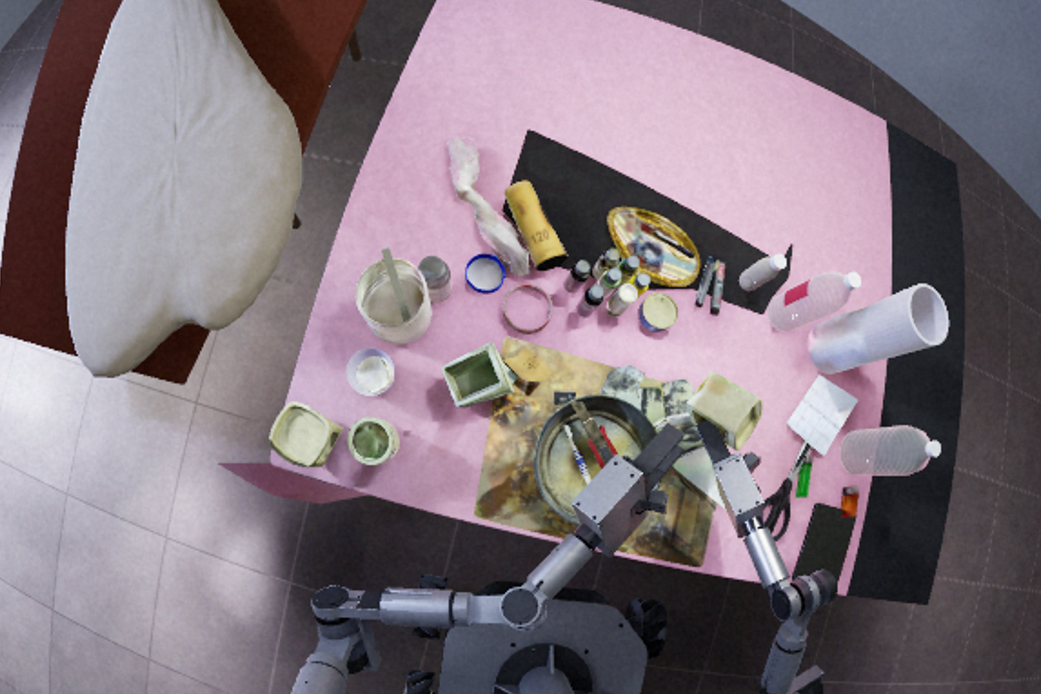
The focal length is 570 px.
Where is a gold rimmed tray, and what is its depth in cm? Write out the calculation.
Pixel: (660, 258)
Endpoints: (608, 224), (699, 270)
Size in the image = √((699 − 608)² + (270 − 224)²) = 102 px
Physical size ≈ 18.8 cm
Depth = focal length × physical size ÷ size in the image = 570 × 18.8 ÷ 102 = 105.1 cm
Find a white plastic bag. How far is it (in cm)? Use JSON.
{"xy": [462, 171], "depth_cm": 95.4}
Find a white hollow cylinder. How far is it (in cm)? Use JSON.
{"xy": [914, 313], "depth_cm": 77.9}
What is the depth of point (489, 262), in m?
0.968
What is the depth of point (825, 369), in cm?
97.6
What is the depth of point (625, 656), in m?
1.319
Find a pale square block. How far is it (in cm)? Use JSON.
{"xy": [740, 407], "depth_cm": 77.8}
